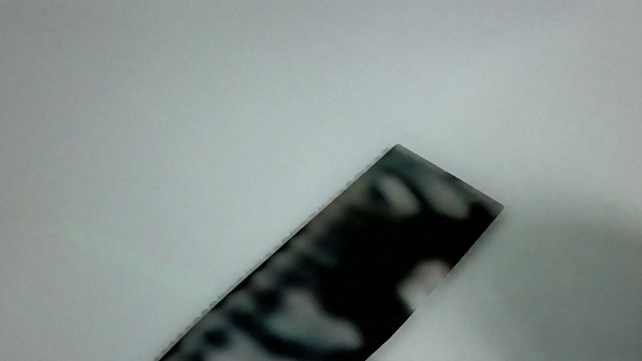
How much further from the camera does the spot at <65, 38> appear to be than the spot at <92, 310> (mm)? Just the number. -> 74
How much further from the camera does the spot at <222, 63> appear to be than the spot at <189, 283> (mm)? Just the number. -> 57
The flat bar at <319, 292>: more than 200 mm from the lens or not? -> Yes
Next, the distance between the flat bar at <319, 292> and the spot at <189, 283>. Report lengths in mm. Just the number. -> 33
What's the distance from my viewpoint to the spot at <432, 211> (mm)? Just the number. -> 341
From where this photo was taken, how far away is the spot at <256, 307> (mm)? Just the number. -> 323
